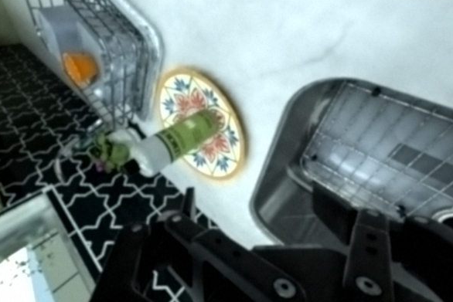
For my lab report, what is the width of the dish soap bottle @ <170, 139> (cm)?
5.9 centimetres
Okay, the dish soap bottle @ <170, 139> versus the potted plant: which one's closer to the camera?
The dish soap bottle
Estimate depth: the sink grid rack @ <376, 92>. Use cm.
41.7 centimetres
